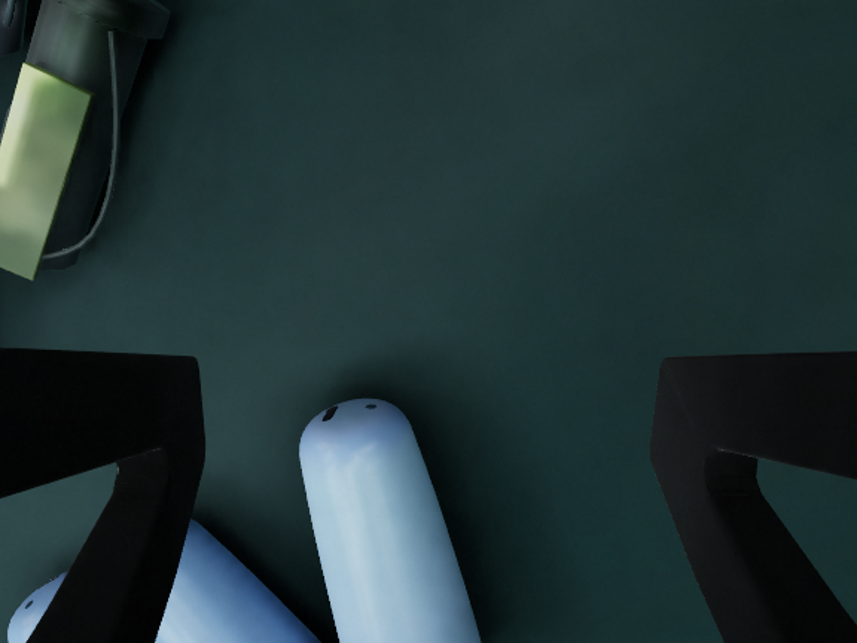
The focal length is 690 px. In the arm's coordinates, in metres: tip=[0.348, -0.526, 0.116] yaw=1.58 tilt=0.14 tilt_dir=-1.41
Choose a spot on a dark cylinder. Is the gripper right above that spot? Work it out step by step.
Dark cylinder: at (40, 173)
Where the gripper would land: (456, 242)
Gap right in the image ≈ -0.099 m
Gap up in the image ≈ 0.020 m
Image right, in the arm's axes = (cos(yaw), sin(yaw)) = (cos(1.58), sin(1.58)) = (-0.009, 1.000)
Image up, in the arm's axes = (-sin(yaw), cos(yaw)) = (-1.000, -0.009)
Move = gap right × image right + gap up × image up = -0.099 × (-0.009, 1.000) + 0.020 × (-1.000, -0.009) = (-0.019, -0.099) m
Goal = tip + move = (0.348, -0.526) + (-0.019, -0.099) = (0.329, -0.625) m
Distance to move = √((-0.019)² + (-0.099)²) = 0.101 m
Lined up (within 0.02 m)? 0.101 ≥ 0.02, so no
